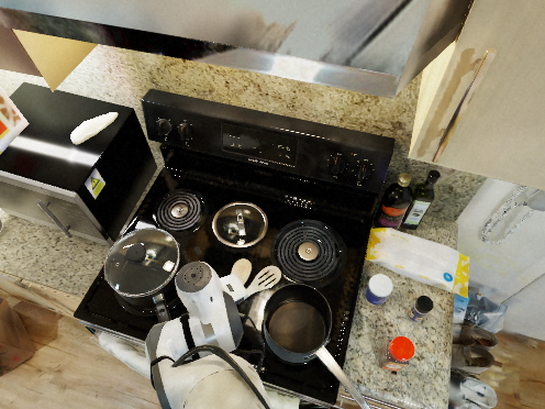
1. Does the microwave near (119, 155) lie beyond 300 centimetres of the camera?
No.
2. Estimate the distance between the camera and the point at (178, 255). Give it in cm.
104.1 centimetres.
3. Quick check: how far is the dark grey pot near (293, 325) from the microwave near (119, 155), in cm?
73.8 centimetres.
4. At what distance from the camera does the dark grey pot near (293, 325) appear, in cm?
101.0 centimetres.
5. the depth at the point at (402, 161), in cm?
109.9 centimetres.
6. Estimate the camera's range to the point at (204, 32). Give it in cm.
44.0 centimetres.
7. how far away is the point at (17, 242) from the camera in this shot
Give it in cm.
127.1 centimetres.
